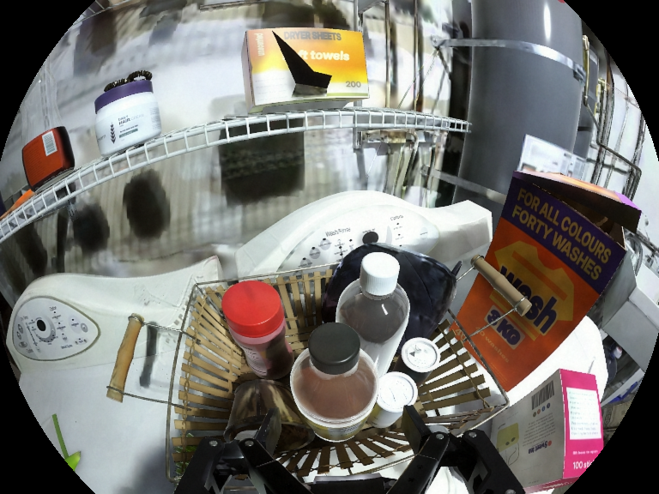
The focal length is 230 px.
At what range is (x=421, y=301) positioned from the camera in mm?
281

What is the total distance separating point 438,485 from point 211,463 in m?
0.261

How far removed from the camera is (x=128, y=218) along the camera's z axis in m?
0.459

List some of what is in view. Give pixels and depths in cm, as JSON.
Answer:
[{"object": "orange box", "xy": [327, 55], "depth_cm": 26.4}, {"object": "basket", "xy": [128, 341], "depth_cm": 17.3}, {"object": "white jar", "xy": [142, 108], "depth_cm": 18.8}]

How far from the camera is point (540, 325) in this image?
18.8 centimetres

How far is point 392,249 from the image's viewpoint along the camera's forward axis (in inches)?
12.62

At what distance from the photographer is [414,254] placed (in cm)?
29.8

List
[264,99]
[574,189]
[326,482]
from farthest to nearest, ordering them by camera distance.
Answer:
[264,99]
[574,189]
[326,482]

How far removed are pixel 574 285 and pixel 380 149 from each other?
705mm

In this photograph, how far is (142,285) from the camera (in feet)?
1.087

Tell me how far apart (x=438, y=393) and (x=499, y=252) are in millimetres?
185

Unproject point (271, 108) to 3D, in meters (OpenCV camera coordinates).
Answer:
(-0.088, -0.212, 0.308)

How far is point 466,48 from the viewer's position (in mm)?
639

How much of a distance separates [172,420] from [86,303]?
0.251m

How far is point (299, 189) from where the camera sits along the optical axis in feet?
2.239

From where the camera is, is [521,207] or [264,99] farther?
[264,99]

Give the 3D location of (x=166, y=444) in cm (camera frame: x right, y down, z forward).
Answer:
(-14.6, 17.8, 11.9)

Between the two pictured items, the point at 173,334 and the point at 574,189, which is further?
the point at 173,334
